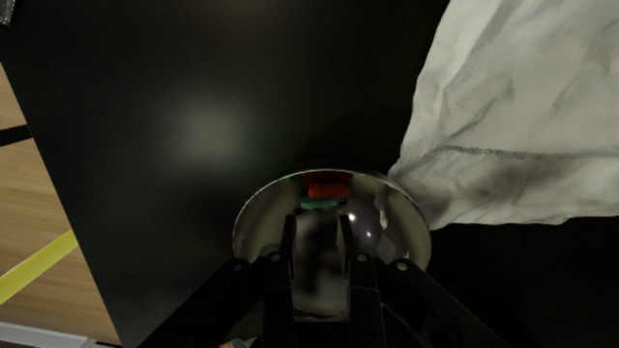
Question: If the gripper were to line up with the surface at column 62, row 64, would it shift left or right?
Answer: left

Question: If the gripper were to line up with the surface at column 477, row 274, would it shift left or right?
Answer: right

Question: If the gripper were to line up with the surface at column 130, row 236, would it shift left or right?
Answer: left

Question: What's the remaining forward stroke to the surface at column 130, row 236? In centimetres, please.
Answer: ~5.6 cm

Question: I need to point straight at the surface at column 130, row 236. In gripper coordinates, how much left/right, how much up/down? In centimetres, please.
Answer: 18.9 cm left, then 5.5 cm down

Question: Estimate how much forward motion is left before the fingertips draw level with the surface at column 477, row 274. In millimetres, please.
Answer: ~29 mm

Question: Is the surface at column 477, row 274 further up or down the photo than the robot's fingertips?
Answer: down

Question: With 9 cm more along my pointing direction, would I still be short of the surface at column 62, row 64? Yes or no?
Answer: no

